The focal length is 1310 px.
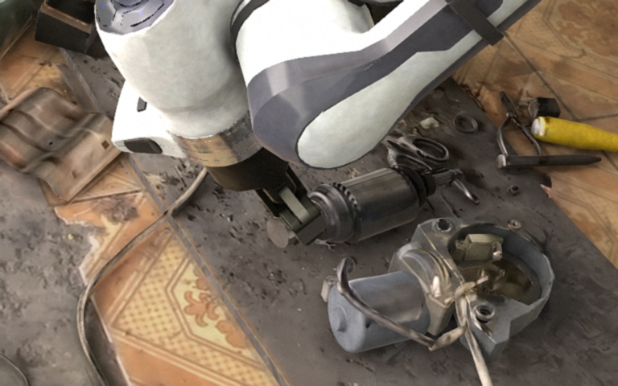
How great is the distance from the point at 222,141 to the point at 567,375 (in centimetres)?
39.9

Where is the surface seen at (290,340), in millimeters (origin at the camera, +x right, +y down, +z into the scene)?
(-15, 125, 1111)

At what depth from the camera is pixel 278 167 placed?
1030 mm

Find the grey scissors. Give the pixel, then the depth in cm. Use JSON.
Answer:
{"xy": [393, 152], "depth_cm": 130.9}

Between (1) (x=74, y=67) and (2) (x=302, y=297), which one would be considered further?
(1) (x=74, y=67)

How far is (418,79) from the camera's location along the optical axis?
841 millimetres

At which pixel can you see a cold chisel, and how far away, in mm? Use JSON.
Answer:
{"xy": [522, 160], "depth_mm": 1336}

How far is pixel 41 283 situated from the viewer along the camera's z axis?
1.114 meters

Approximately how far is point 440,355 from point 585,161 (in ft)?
1.118

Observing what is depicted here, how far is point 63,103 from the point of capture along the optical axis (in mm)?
1256

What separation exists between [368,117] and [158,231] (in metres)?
0.395

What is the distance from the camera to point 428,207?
127.2 cm

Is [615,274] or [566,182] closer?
[615,274]

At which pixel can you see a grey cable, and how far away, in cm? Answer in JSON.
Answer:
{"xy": [80, 307], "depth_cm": 109.1}

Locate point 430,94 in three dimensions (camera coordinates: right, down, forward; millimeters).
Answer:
(131, -106, 1404)

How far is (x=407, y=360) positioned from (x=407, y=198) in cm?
16.1

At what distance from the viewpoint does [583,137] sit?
1.381m

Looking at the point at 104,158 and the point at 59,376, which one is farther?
the point at 104,158

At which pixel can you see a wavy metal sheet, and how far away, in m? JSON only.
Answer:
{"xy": [72, 156], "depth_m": 1.203}

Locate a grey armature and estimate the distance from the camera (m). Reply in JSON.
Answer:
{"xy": [395, 186], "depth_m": 1.202}

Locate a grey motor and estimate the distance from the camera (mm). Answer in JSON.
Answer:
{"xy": [446, 279], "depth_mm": 1090}

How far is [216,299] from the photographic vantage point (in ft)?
3.744

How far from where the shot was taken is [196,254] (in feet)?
3.816
